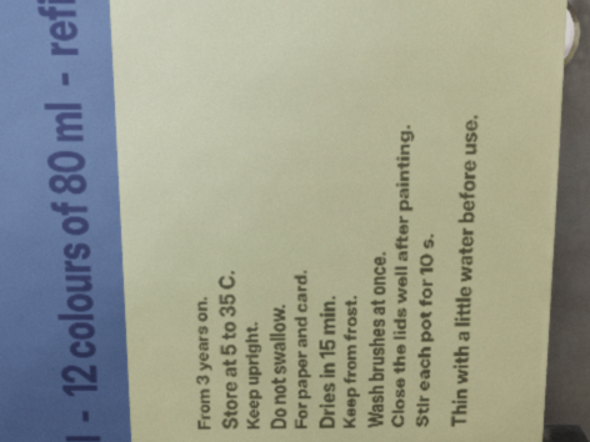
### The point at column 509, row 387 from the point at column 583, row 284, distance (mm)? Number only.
46

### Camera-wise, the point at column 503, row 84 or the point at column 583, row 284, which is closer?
point at column 503, row 84

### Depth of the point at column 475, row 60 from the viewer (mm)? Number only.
116

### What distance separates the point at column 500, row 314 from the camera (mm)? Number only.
123

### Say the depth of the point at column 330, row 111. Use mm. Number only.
118

